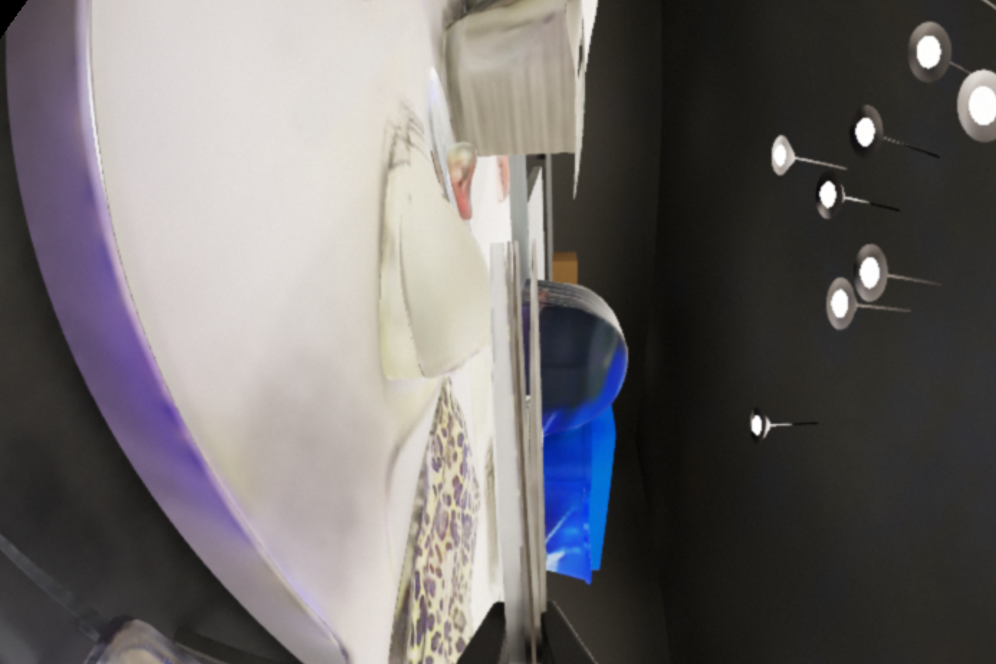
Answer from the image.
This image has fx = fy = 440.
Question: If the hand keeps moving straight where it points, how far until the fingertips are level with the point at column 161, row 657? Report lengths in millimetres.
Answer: approximately 105mm

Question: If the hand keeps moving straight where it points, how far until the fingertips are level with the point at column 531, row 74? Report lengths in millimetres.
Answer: approximately 256mm

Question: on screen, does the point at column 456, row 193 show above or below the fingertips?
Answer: above

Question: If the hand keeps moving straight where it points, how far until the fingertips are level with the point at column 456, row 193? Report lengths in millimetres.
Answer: approximately 265mm

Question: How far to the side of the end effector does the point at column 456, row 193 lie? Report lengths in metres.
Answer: left: 0.05m

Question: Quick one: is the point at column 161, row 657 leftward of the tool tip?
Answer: yes

